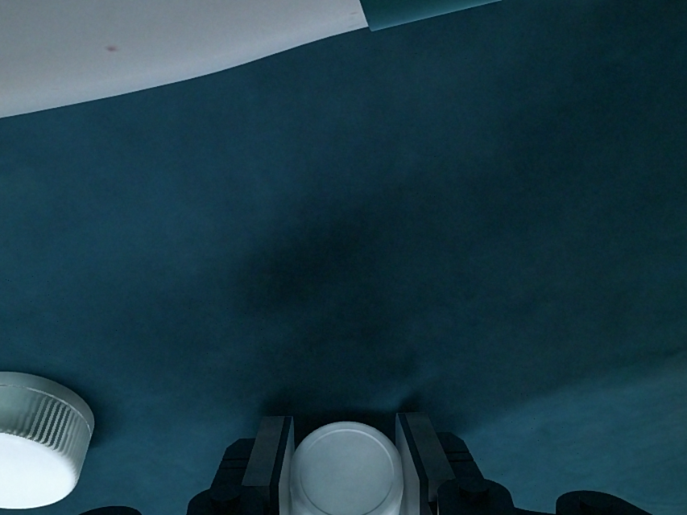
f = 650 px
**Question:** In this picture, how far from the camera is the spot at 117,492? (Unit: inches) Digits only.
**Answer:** 6.8

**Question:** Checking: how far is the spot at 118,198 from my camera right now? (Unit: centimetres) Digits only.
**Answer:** 11.1

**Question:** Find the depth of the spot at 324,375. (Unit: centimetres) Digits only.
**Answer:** 14.4

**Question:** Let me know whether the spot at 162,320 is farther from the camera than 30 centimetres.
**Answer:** No.

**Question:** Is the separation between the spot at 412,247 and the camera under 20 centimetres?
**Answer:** Yes.

